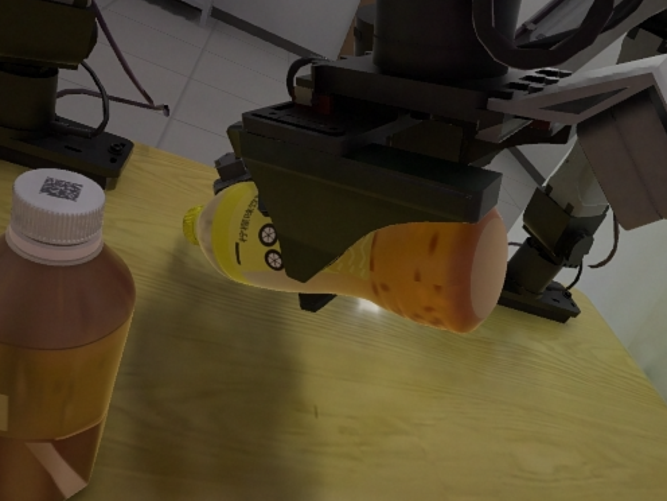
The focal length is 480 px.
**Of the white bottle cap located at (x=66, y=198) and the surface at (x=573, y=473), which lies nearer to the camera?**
Should be the white bottle cap located at (x=66, y=198).

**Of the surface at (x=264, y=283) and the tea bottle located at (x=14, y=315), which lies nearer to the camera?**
Should be the tea bottle located at (x=14, y=315).

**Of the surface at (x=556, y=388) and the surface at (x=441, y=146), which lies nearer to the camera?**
Should be the surface at (x=441, y=146).

